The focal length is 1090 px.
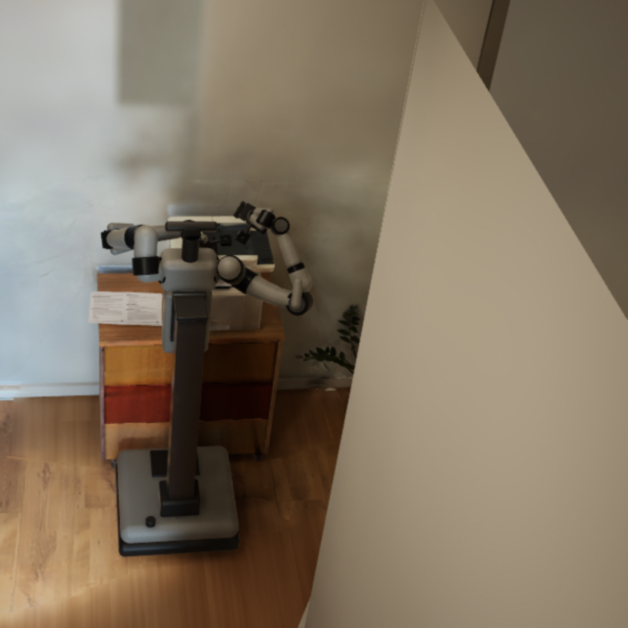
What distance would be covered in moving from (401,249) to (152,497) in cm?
206.1

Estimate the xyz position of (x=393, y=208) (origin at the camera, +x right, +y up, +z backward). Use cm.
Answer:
(21.3, 28.1, -289.8)

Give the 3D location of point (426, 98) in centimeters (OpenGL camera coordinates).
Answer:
(27.0, 51.7, -261.5)

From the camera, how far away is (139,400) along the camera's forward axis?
4580 millimetres

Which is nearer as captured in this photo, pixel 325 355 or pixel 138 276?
pixel 138 276

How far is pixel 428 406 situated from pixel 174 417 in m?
1.64

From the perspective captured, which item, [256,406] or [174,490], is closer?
[174,490]

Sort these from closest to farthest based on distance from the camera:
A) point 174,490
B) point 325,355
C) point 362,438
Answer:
point 362,438
point 174,490
point 325,355

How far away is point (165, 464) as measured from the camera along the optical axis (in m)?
4.59

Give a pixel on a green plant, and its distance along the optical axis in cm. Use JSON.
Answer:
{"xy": [319, 357], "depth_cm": 505.0}

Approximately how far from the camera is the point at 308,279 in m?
3.92

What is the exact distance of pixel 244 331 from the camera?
449.4cm

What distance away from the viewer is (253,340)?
4.47 meters

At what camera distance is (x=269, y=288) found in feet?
12.96

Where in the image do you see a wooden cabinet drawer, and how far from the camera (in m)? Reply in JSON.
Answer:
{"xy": [221, 359], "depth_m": 4.512}

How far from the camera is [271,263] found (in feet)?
14.46

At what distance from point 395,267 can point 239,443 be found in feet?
7.05

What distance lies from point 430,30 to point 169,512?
8.078 ft

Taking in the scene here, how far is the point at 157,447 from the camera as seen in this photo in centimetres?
477.6
